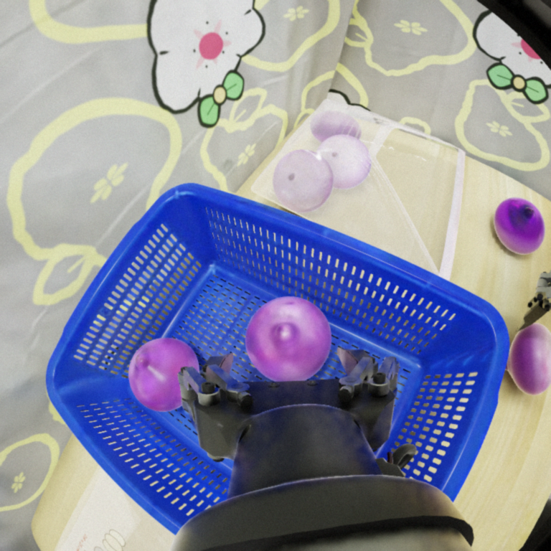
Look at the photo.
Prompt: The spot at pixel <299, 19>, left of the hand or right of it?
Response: Going by the photo, right.

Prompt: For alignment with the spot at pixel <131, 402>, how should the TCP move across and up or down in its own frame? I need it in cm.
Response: The sideways and vertical offset from the gripper's axis to the spot at pixel <131, 402> is 17.0 centimeters to the left and 7.7 centimeters down.

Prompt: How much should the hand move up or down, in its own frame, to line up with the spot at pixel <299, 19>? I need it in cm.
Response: It's 43.9 centimeters up.

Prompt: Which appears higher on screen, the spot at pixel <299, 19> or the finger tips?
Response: The spot at pixel <299, 19> is higher in the image.

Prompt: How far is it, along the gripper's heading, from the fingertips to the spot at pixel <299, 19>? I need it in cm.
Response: 5.5 centimeters more.

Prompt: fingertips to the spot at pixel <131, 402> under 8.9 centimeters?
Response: Nope.

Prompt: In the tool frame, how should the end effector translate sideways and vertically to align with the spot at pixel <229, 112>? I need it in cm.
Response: You'd move 7.1 centimeters to the left and 28.6 centimeters up.

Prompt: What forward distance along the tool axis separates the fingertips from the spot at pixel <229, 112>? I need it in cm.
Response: Around 10.2 centimeters to go.

